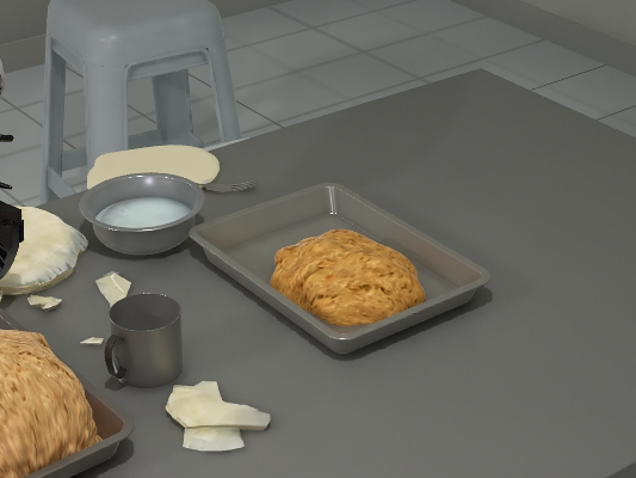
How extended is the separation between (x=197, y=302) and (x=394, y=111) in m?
0.727

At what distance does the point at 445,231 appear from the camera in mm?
2246

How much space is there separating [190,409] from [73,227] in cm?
54.2

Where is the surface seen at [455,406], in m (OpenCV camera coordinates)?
(0.173, 0.212, 1.843)

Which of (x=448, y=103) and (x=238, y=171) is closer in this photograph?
(x=238, y=171)

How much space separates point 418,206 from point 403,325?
14.67 inches

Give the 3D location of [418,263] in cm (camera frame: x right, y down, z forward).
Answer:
(14.8, 3.6, 215.2)

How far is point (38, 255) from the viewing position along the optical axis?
2109 millimetres

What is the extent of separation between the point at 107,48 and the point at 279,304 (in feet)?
5.487

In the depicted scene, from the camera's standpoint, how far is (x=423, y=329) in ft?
6.567

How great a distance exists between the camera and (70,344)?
6.457ft

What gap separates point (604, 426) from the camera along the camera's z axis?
5.929 ft

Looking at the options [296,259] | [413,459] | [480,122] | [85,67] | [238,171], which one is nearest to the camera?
[413,459]

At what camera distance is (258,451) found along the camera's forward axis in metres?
1.763

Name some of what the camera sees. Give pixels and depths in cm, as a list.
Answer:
- steel mug [153, 363]: 185.9 cm
- steel tray [283, 226]: 224.5 cm

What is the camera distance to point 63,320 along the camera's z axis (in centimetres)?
202.1

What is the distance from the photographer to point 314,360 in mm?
1935

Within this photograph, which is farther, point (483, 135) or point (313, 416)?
point (483, 135)
